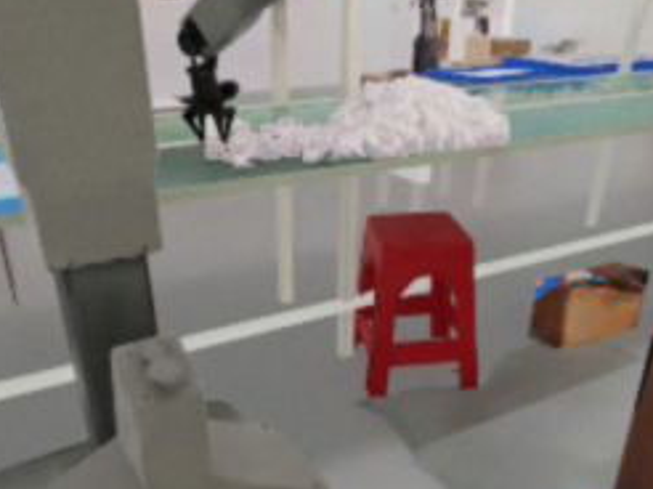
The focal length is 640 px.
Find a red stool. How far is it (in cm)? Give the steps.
Location: (428, 245)
Edge pixels: (411, 212), (415, 363)
Span in pixels = √((415 - 411)² + (363 - 212)²) = 151 px
Actual span ≈ 43.9 cm
Distance = focal length × actual span / span in pixels = 640 × 43.9 / 151 = 186.1 cm
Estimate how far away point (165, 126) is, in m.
1.768
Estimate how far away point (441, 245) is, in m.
1.702
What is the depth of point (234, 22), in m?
1.226
